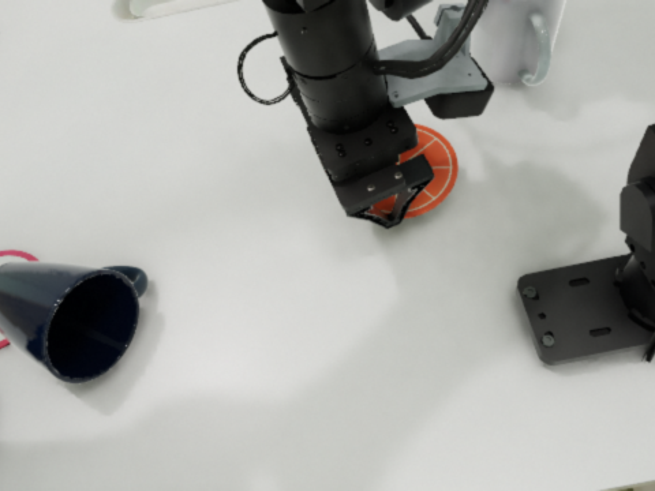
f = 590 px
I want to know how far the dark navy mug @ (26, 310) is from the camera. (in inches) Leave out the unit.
16.3
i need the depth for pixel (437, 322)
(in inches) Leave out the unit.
17.9
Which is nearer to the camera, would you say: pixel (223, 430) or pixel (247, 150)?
pixel (223, 430)
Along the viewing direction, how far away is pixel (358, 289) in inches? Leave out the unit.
18.8
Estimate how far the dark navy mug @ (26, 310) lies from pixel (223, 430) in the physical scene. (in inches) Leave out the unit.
6.4
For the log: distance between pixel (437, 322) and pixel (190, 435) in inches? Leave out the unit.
8.1
